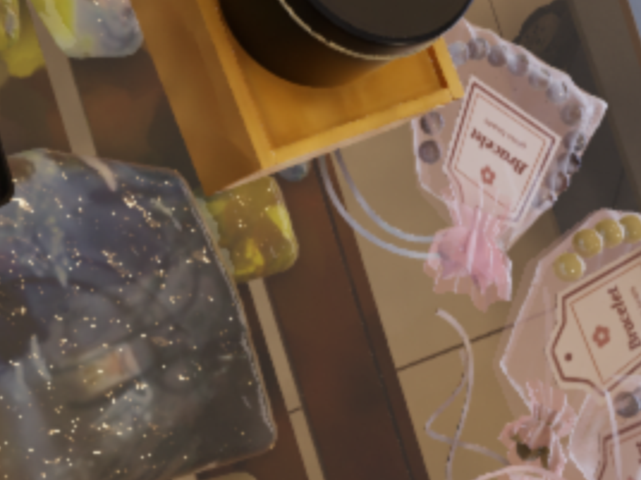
Prompt: Is it the case that the packaged bead bracelet seen at [563, 349] is closer to the camera than the point at [405, 48]? Write 1 for yes and 0 for no.
Response: 0

Prompt: Is it the case that the point at [438, 409] is closer to the camera than the point at [226, 108]? Write 1 for yes and 0 for no.
Response: 0

Prompt: Is it the case that the point at [639, 8] is closer to the camera than the point at [369, 53]? Write 1 for yes and 0 for no.
Response: 0

